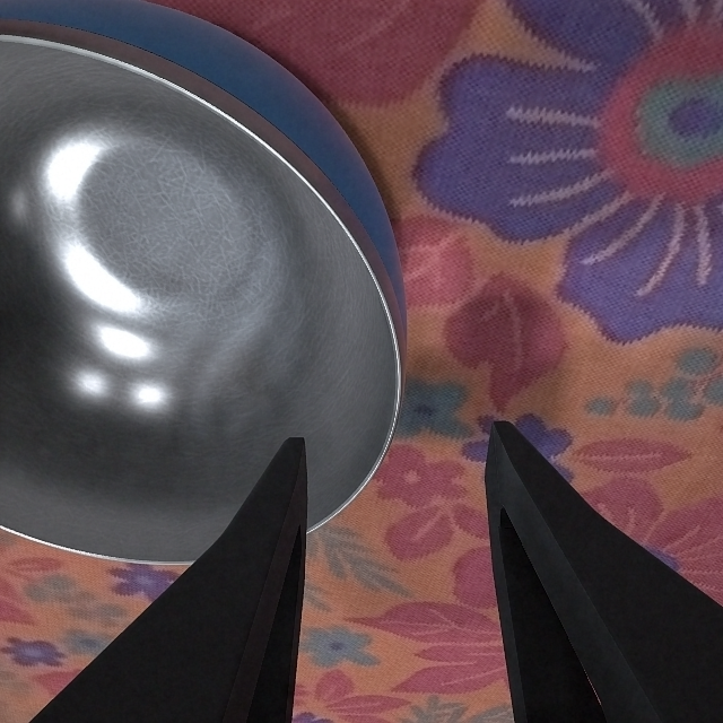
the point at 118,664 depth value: 0.073 m.
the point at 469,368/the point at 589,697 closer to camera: The point at 589,697.
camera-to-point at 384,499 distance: 0.260 m.
